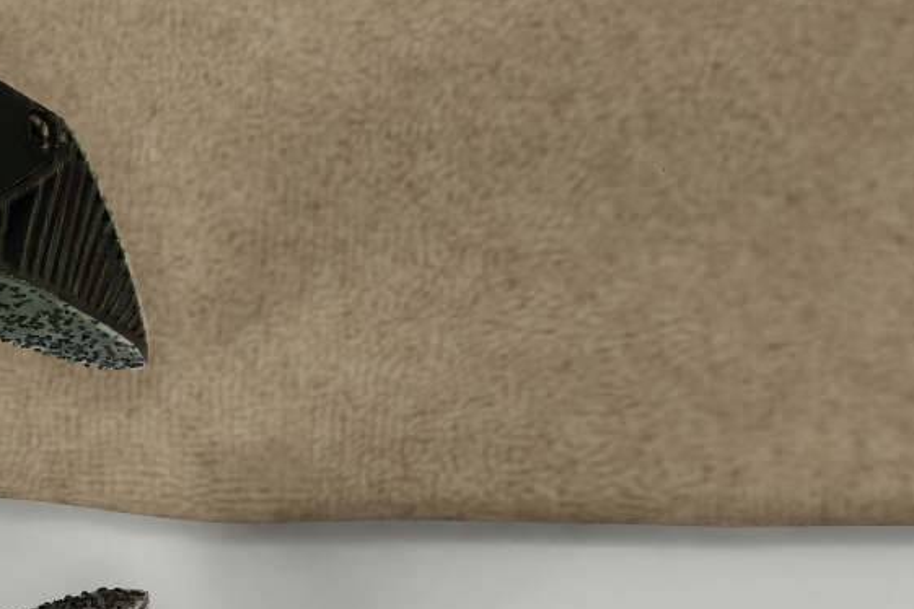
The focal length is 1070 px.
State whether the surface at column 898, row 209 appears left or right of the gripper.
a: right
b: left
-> a: right
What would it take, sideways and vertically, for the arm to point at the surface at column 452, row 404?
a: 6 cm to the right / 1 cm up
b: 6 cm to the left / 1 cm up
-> a: 6 cm to the right / 1 cm up
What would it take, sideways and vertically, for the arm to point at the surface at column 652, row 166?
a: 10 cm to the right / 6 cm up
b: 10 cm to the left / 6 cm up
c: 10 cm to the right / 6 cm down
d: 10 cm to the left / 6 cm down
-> a: 10 cm to the right / 6 cm up
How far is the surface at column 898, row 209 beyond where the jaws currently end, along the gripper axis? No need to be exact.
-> 2 cm
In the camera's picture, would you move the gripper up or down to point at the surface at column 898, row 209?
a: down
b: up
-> b: up
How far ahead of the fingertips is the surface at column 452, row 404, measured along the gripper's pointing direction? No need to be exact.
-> 1 cm
